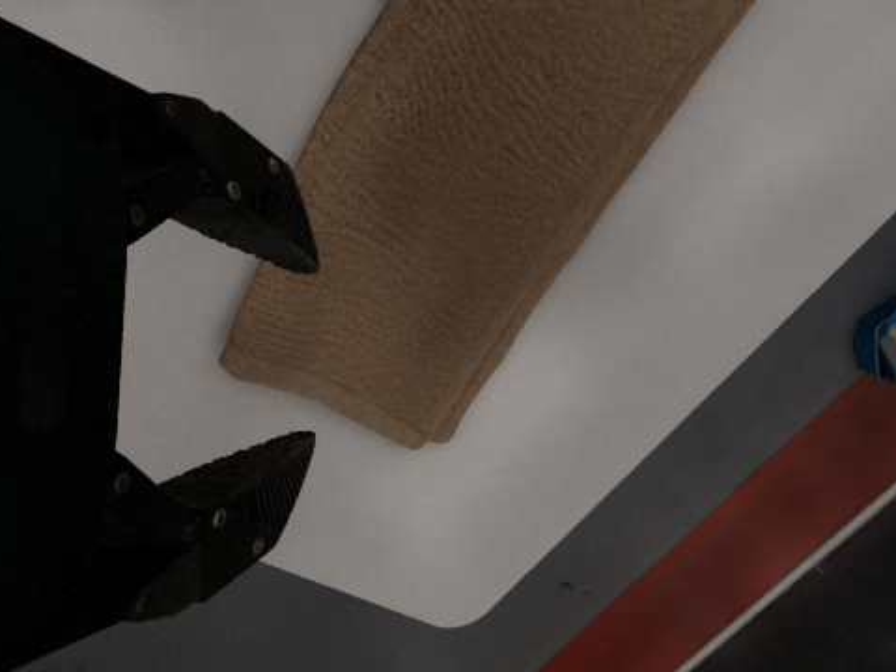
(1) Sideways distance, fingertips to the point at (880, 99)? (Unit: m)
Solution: That's 0.355 meters to the right.
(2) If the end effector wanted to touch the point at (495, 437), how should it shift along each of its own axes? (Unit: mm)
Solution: You'd move 80 millimeters to the right, 66 millimeters down and 139 millimeters forward.
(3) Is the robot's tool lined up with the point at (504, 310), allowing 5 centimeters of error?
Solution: No.
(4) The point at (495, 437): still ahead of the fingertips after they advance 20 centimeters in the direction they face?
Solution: No.
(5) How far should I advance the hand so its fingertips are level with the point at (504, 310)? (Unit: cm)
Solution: About 8.6 centimeters along the axis.
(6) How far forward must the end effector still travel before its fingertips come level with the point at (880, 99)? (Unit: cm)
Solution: Something like 12.4 centimeters.
